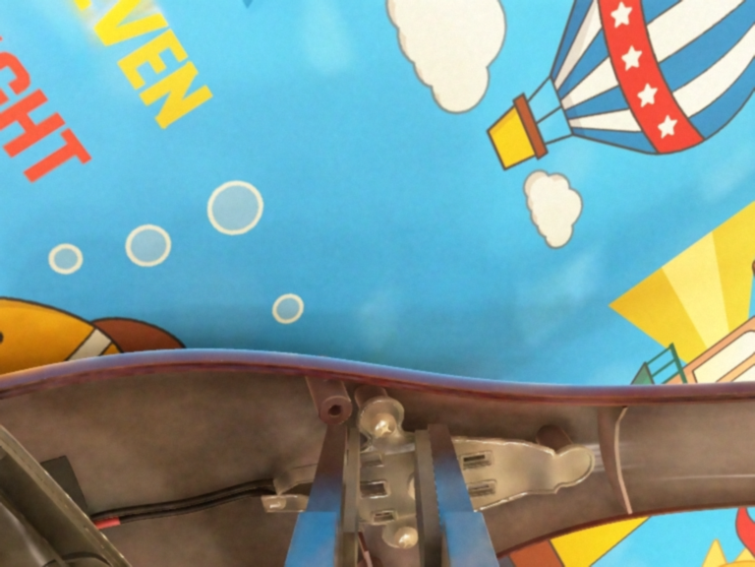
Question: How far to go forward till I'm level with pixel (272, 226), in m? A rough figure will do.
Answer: 0.03 metres

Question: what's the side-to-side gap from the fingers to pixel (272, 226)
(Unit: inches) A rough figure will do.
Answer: left by 1 inch

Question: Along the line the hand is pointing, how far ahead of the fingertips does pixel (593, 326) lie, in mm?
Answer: 70 millimetres

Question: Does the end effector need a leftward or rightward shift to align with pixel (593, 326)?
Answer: right

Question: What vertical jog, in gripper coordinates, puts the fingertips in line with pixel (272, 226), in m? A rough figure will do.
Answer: up by 0.05 metres

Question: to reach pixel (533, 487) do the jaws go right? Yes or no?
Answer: yes

